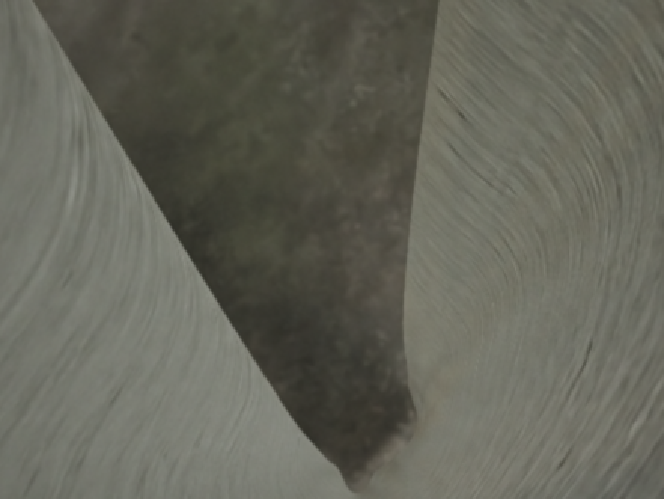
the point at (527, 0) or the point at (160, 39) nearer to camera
point at (527, 0)
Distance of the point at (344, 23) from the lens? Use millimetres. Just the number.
1443
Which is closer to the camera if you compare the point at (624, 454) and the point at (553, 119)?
point at (624, 454)
